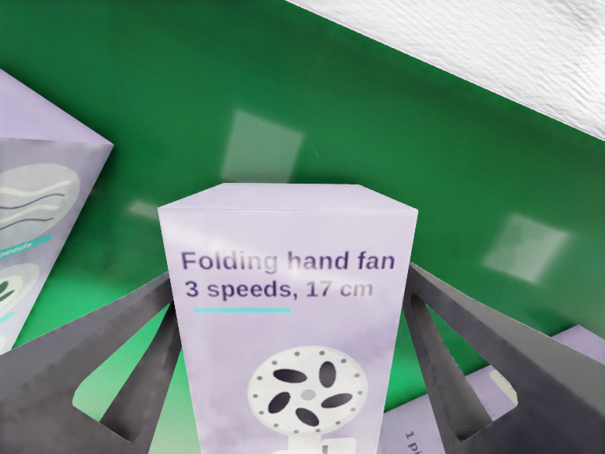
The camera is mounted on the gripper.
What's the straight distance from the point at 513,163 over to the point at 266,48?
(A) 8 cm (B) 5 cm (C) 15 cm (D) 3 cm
(C) 15 cm
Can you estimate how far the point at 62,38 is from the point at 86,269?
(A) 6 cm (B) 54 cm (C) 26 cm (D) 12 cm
(D) 12 cm
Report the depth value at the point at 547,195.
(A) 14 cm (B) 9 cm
(A) 14 cm
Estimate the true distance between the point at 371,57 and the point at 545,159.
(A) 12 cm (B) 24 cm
(A) 12 cm
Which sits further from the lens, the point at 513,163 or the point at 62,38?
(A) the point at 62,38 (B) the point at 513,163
(B) the point at 513,163
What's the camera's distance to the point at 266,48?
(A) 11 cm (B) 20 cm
(A) 11 cm
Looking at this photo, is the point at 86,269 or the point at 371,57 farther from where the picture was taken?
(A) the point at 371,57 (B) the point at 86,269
(B) the point at 86,269
